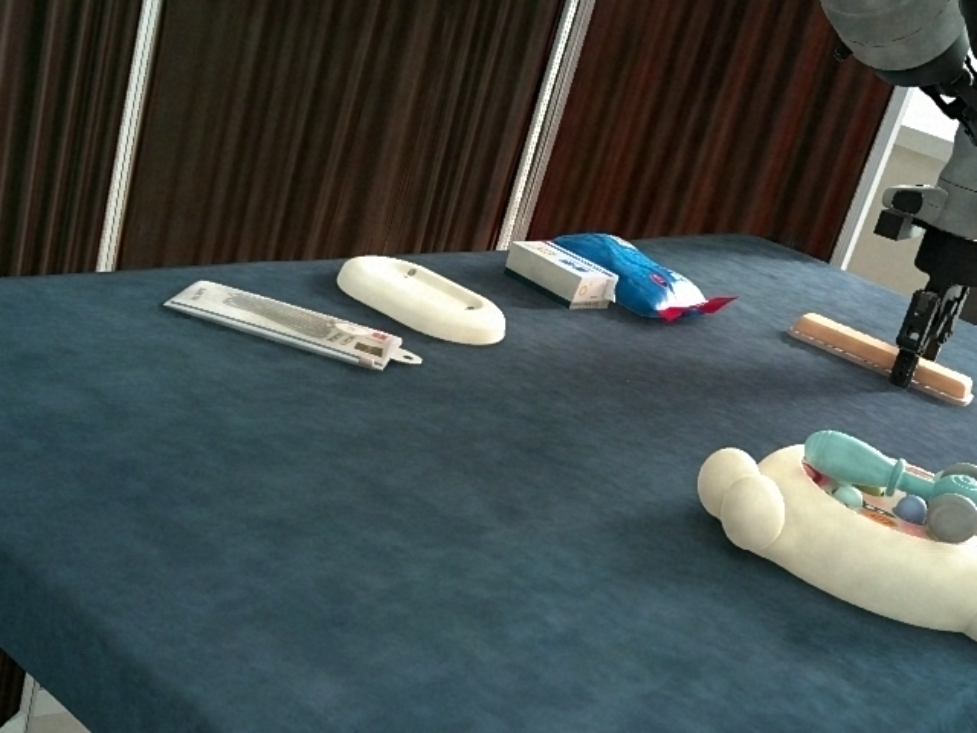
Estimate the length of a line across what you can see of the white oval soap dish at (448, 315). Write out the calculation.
Physical size ~ 15.9 cm
Edge pixels: (346, 262), (500, 339)
Size in pixels = sqrt((500 - 346)**2 + (339 - 262)**2) = 172 px
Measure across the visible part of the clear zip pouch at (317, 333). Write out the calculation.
Physical size ~ 19.7 cm
Edge pixels: (181, 293), (419, 363)
Size in pixels = sqrt((419 - 181)**2 + (363 - 293)**2) = 248 px
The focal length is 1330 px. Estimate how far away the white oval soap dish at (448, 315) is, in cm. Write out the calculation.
Distance = focal length * physical size / size in pixels = 1330 * 15.9 / 172 = 122.9 cm
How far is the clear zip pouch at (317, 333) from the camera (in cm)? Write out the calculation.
Distance = focal length * physical size / size in pixels = 1330 * 19.7 / 248 = 105.6 cm
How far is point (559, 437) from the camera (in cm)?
100.3
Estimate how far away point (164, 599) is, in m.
0.663
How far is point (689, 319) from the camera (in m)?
1.410
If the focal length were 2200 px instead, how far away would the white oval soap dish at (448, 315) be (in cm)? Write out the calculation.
Distance = focal length * physical size / size in pixels = 2200 * 15.9 / 172 = 203.4 cm
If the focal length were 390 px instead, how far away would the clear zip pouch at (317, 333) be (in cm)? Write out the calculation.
Distance = focal length * physical size / size in pixels = 390 * 19.7 / 248 = 31.0 cm
